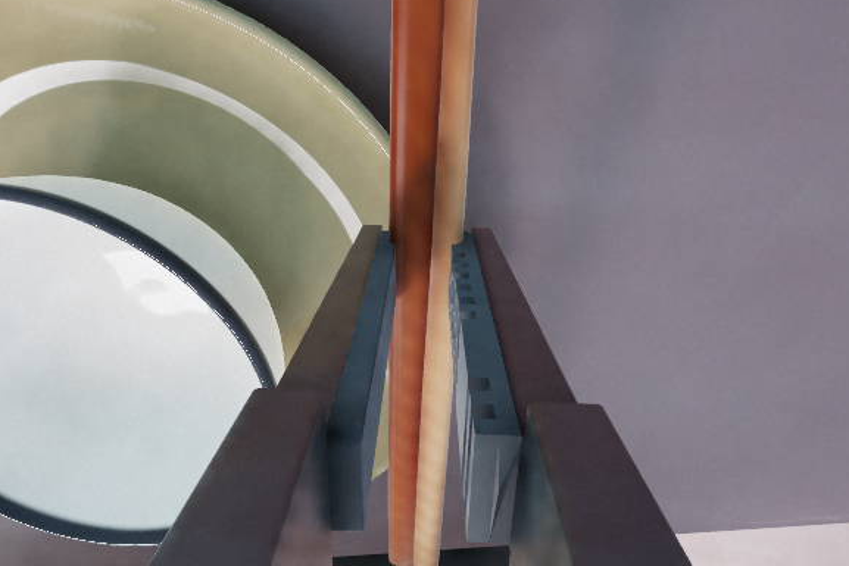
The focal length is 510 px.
Given the gripper's current pointing direction, how far ahead of the fingertips is the point at (561, 34)?
Roughly 7 cm

Quick one: fingertip distance to the point at (38, 243)?
Roughly 13 cm

In the wrist camera image, what side-to-side and up-down translation aligns the tool tip with the point at (561, 34)?
Right by 4 cm; up by 4 cm

